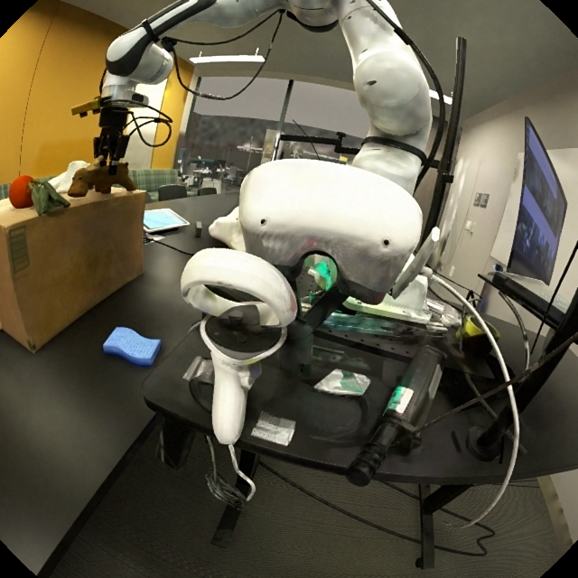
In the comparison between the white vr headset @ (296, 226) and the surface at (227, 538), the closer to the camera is the white vr headset @ (296, 226).
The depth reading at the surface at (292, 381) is 296 millimetres.
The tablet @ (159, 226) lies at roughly 1108 millimetres from the camera.
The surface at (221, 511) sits 722 millimetres from the camera.
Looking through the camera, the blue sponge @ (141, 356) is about 429 millimetres away.
